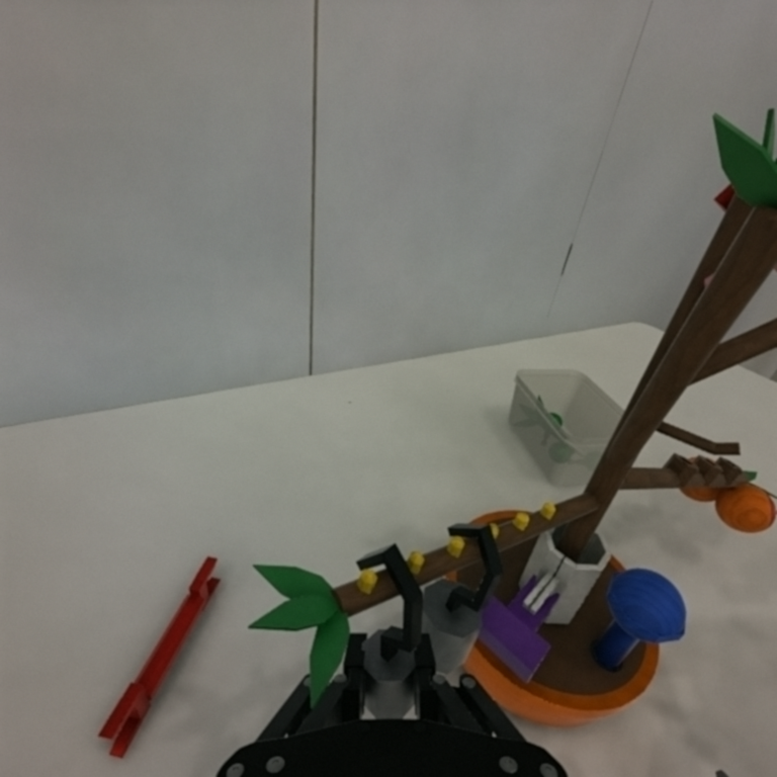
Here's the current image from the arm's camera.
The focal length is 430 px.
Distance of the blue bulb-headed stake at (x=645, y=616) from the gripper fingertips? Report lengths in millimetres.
approx. 124 millimetres

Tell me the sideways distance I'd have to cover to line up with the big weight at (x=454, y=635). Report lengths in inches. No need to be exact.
1 inch to the right

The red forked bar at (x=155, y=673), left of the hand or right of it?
left

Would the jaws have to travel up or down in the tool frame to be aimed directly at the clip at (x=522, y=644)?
down

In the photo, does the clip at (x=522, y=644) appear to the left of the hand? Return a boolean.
false

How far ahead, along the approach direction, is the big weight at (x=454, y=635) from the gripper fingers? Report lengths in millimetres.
approx. 6 millimetres

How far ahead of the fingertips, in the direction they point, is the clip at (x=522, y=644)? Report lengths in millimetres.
approx. 32 millimetres

